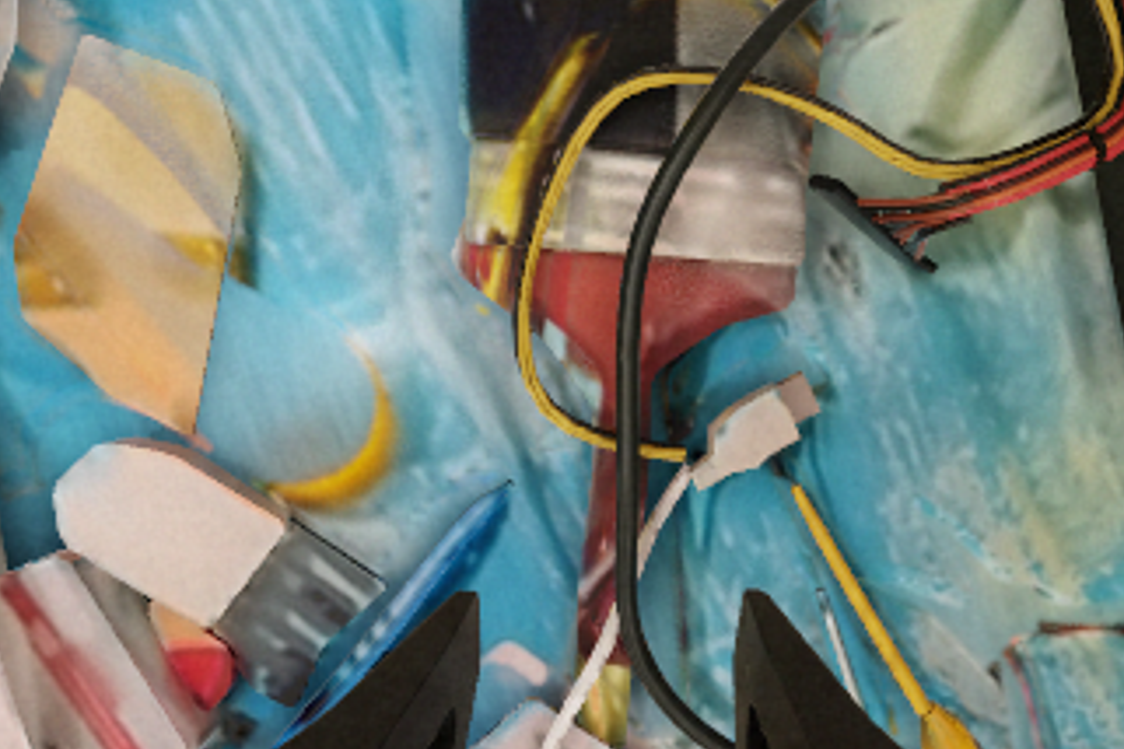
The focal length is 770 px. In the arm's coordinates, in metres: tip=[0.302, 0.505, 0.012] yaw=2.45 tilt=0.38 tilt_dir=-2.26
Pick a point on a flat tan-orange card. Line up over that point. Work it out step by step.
Flat tan-orange card: pixel (113, 218)
Spot straight below the gripper: (624, 463)
Offset right in the image ≈ -0.161 m
Offset up in the image ≈ 0.059 m
Image right, in the arm's axes = (cos(yaw), sin(yaw)) = (cos(2.45), sin(2.45)) = (-0.770, 0.638)
Image up, in the arm's axes = (-sin(yaw), cos(yaw)) = (-0.638, -0.770)
Move = offset right × image right + offset up × image up = -0.161 × (-0.770, 0.638) + 0.059 × (-0.638, -0.770) = (0.086, -0.148) m
New position = tip + move = (0.302, 0.505) + (0.086, -0.148) = (0.388, 0.357) m
Length of the move = √(0.086² + (-0.148)²) = 0.171 m
Lined up already (within 0.02 m)? 0.171 ≥ 0.02, so no
